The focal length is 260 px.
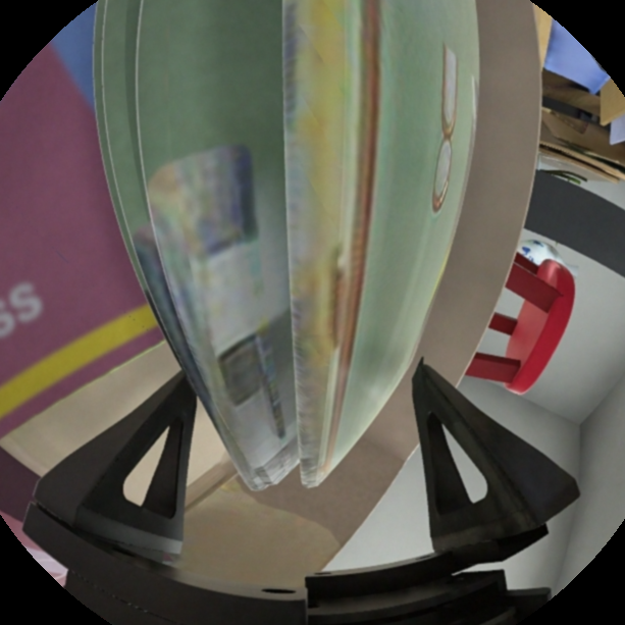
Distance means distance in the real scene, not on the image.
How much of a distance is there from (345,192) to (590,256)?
237 mm

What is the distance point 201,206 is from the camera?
3.1 centimetres

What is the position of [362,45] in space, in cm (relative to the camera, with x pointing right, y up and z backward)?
(0.5, 2.6, -1.5)

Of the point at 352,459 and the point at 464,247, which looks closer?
the point at 464,247

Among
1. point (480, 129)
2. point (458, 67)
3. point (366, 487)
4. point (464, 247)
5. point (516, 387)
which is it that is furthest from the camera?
point (516, 387)

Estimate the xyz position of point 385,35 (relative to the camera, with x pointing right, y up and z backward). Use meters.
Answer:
(0.008, 0.031, -0.016)

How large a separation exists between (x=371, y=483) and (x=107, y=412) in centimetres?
19.7

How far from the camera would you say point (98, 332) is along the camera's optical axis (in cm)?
4.8

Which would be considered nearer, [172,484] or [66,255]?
[66,255]

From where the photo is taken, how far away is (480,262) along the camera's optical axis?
98 millimetres

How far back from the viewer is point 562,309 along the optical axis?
26.2 centimetres

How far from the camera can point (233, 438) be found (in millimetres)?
69

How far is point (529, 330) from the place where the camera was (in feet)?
1.182

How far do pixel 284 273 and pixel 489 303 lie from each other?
0.337 ft

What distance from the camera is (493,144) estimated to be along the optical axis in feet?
0.230

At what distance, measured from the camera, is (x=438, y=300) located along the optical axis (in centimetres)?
12.0

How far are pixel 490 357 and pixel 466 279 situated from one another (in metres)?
0.370

